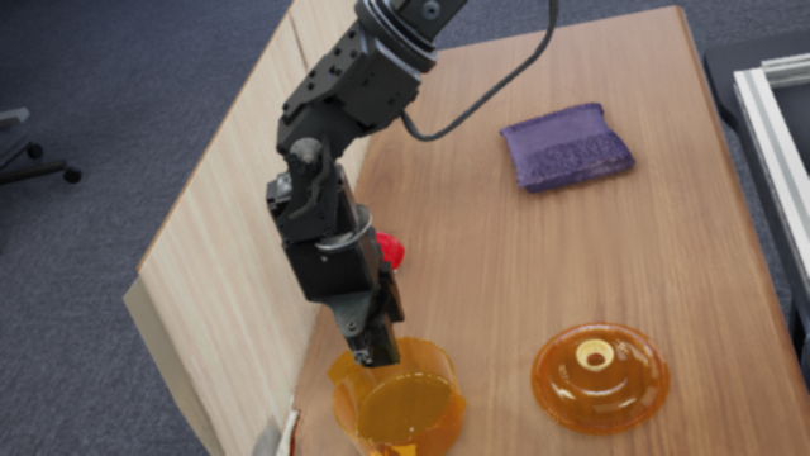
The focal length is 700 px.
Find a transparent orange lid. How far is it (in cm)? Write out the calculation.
Pixel: (606, 399)
Edges: (530, 378), (670, 378)
Span in pixels = 670 - 530 = 140 px
Real span ≈ 8.9 cm
Depth = focal length × real span / span in pixels = 700 × 8.9 / 140 = 44.5 cm
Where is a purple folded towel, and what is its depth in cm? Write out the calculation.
Pixel: (589, 141)
Edges: (514, 163), (615, 132)
Span in pixels = √((615 - 514)² + (163 - 132)²) = 106 px
Real span ≈ 9.4 cm
Depth = focal length × real span / span in pixels = 700 × 9.4 / 106 = 62.1 cm
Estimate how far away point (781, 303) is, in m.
1.296
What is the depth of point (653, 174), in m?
0.597
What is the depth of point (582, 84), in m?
0.727
